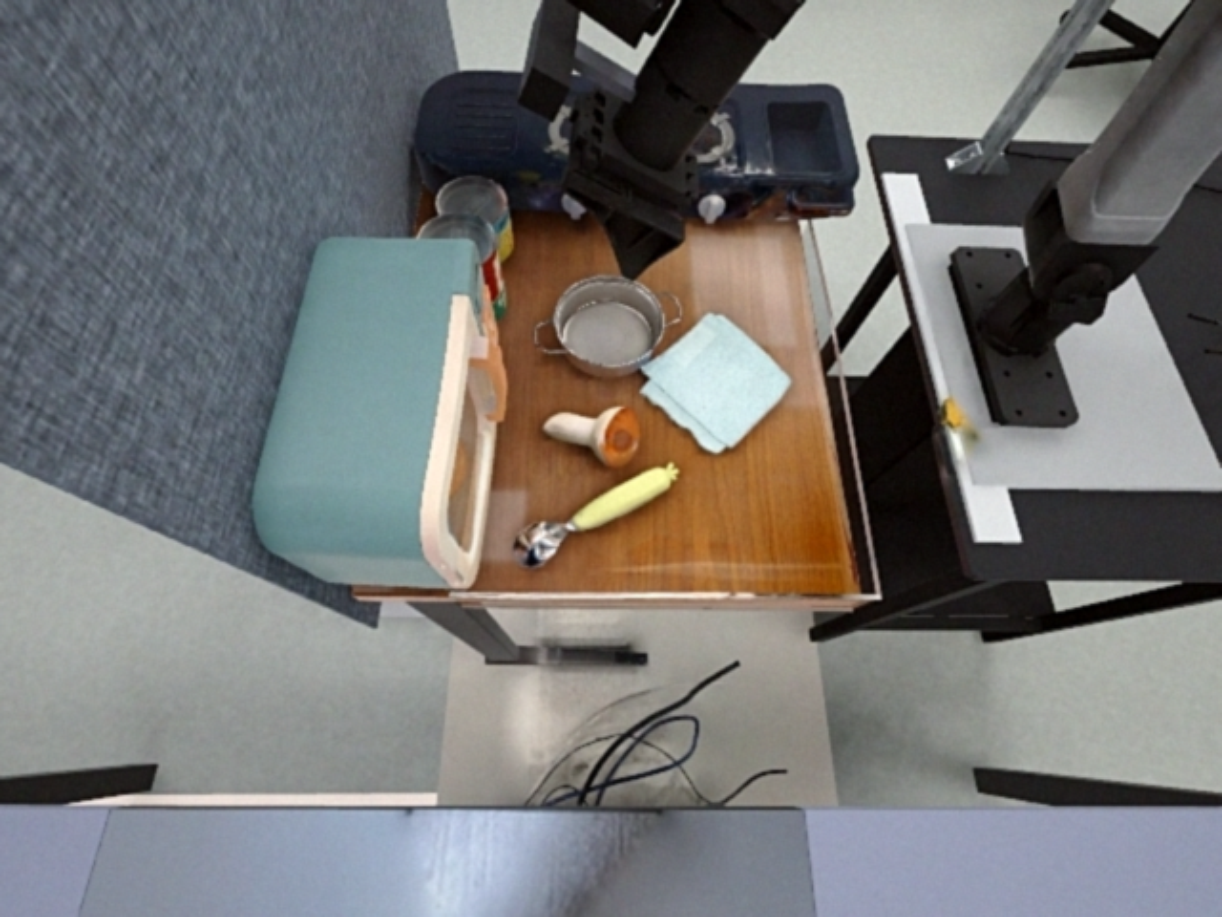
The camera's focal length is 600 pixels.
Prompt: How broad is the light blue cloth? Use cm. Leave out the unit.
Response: 10.8

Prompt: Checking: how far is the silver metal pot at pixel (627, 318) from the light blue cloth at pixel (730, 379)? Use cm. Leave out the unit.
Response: 11.8

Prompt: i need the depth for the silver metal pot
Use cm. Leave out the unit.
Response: 57.6

